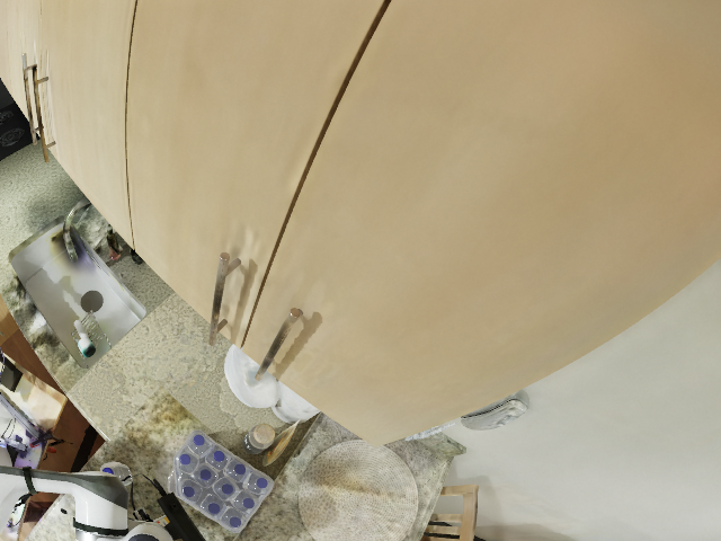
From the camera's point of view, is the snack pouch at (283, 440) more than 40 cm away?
Yes
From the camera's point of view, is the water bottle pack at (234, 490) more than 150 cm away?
No
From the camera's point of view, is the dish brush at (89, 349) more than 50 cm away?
Yes
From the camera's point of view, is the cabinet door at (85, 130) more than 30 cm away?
Yes
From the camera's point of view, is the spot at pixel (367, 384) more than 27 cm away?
Yes
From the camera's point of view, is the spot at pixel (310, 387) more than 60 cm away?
No
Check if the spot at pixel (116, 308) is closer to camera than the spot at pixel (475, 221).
No
